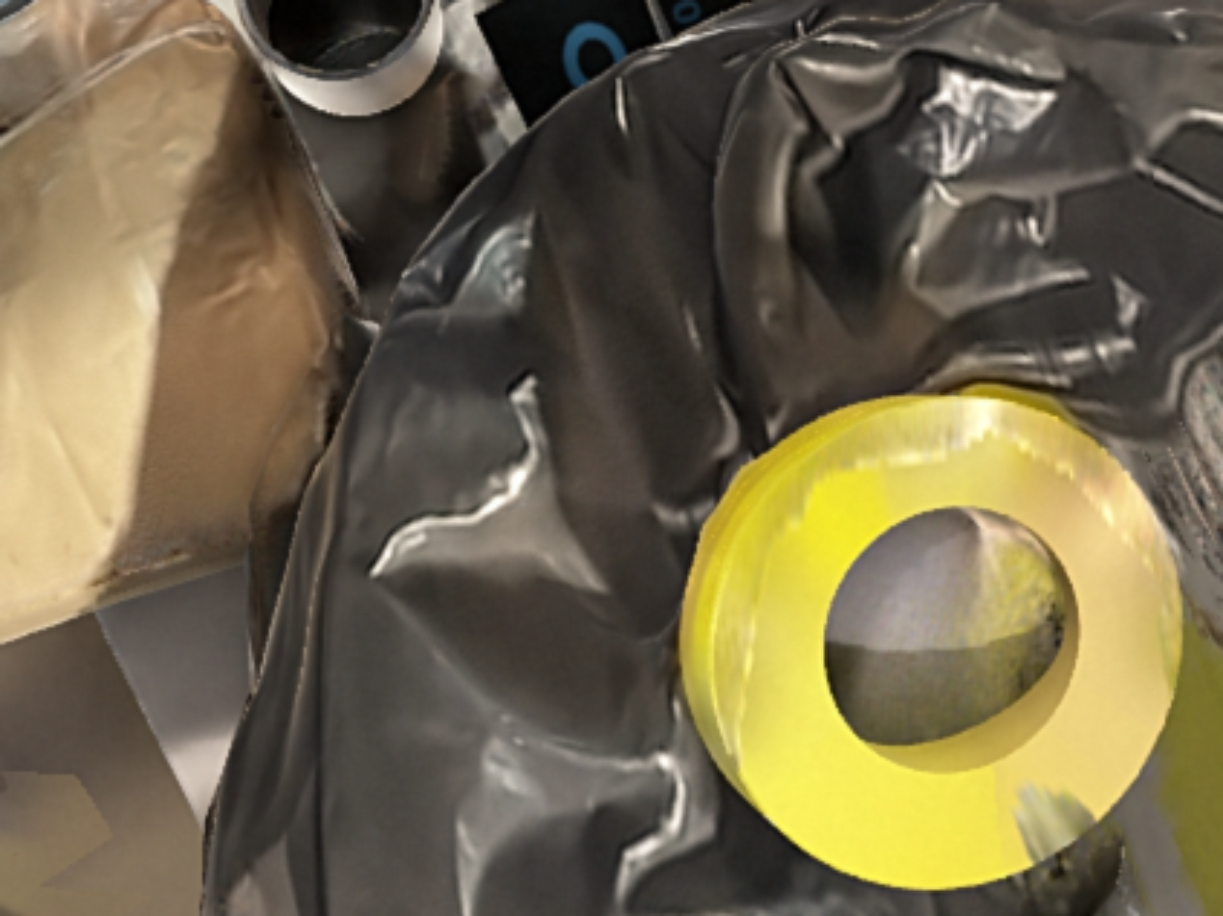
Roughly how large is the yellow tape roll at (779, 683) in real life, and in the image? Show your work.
Physical size ≈ 15.0 cm
Opposite edges: (679, 642), (1181, 642)
Apparent size = 1181 − 679 = 502 px
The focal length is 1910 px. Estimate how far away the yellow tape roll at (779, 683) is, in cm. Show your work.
Depth = focal length × physical size / apparent size = 1910 × 15.0 / 502 = 57.1 cm
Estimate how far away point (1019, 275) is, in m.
0.62
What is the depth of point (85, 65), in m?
0.75
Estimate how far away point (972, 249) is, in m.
0.62
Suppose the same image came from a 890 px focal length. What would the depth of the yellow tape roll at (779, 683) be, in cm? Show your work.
Depth = focal length × physical size / apparent size = 890 × 15.0 / 502 = 26.6 cm
